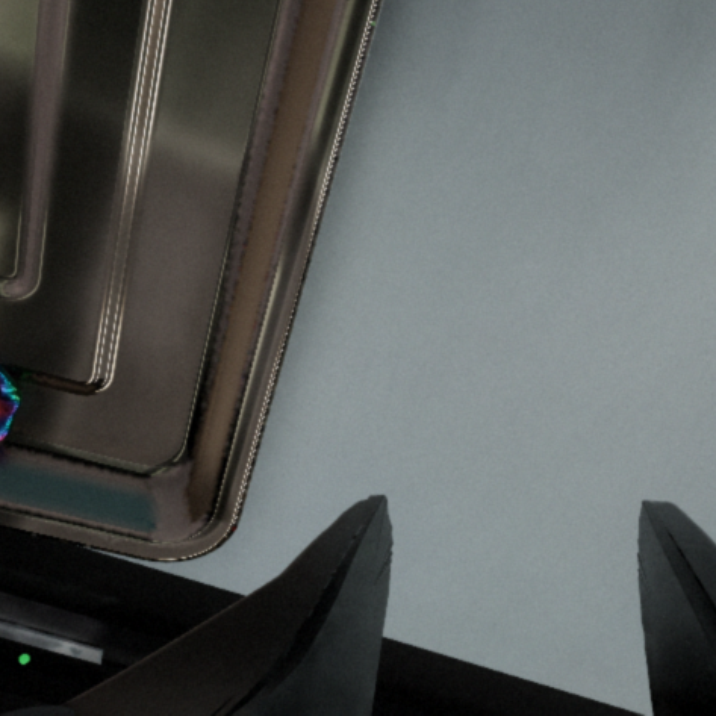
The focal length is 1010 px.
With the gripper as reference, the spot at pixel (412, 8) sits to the left.
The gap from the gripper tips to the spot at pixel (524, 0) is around 11.8 cm.
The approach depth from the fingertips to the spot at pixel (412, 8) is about 11.7 cm.
